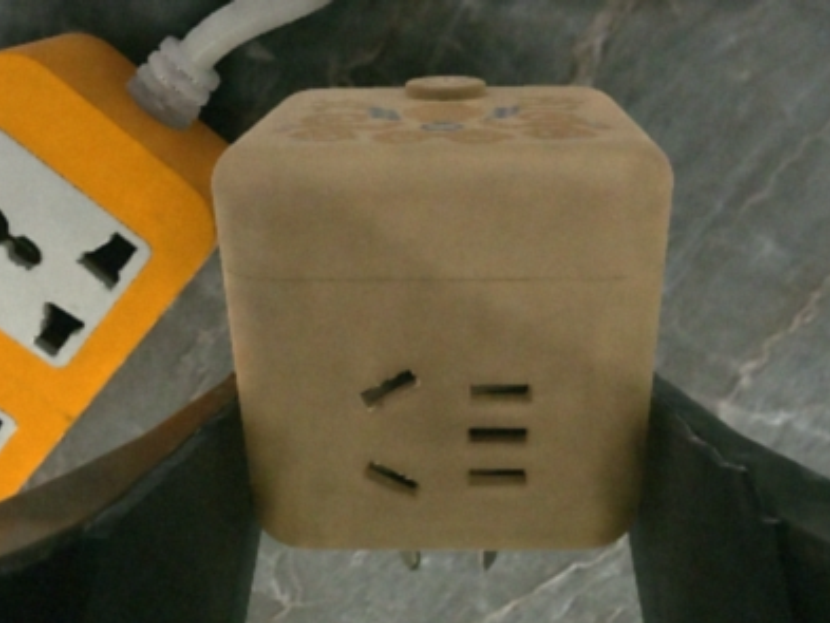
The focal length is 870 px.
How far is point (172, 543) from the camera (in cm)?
9.9
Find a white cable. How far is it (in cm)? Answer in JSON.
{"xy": [218, 36], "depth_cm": 15.6}
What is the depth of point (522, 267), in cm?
10.4
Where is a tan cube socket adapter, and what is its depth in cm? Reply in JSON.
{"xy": [522, 254], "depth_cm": 10.3}
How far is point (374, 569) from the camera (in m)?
0.23
